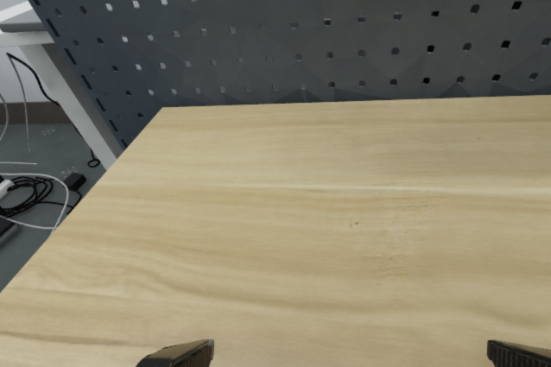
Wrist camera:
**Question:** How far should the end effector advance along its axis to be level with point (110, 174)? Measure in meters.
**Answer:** 0.151

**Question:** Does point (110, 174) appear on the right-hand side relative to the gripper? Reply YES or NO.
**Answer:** NO

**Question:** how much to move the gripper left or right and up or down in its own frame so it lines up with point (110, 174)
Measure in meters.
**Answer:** left: 0.156; up: 0.043

